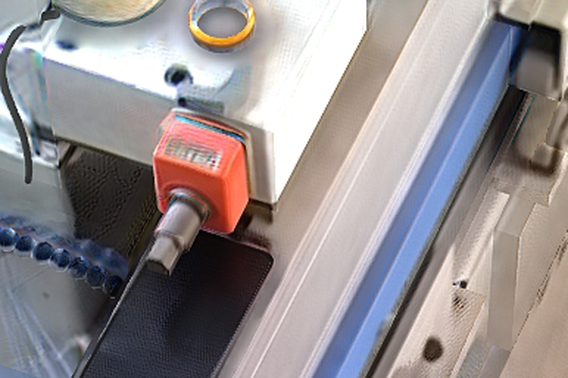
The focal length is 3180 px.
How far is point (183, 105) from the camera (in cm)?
183.8
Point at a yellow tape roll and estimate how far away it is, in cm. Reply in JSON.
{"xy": [224, 46], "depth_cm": 184.7}
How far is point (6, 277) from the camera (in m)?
2.084
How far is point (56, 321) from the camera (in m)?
2.107
